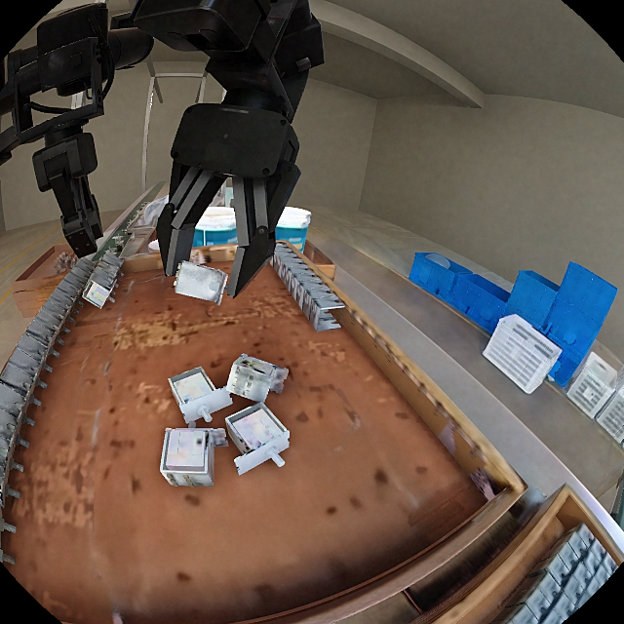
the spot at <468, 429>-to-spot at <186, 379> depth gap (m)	0.032
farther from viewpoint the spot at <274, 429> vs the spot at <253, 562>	spot at <274, 429>
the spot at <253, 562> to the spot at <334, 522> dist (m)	0.055
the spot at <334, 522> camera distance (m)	0.134
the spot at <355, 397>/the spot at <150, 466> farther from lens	spot at <355, 397>
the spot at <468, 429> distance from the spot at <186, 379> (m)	0.220
